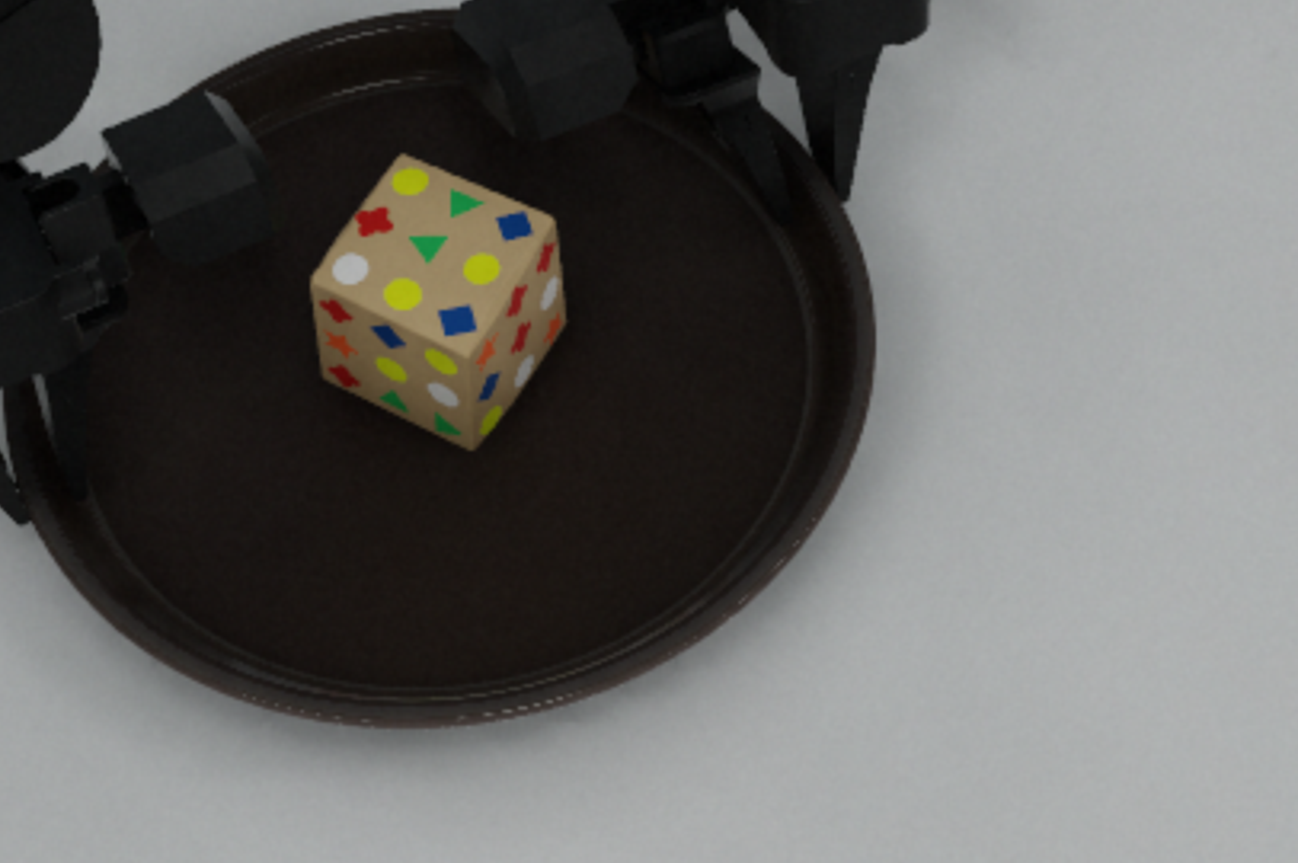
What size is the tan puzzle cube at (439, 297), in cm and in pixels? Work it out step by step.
Physical size ~ 7.6 cm
Edges: (384, 408), (492, 192)
Size in the image = sqrt((492 - 384)**2 + (408 - 192)**2) = 241 px
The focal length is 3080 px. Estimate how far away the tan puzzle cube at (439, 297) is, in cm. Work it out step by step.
Depth = focal length * physical size / size in the image = 3080 * 7.6 / 241 = 97.1 cm
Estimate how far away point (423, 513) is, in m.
0.938
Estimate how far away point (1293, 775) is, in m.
0.873
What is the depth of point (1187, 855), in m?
0.863
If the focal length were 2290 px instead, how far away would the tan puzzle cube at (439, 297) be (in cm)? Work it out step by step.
Depth = focal length * physical size / size in the image = 2290 * 7.6 / 241 = 72.2 cm
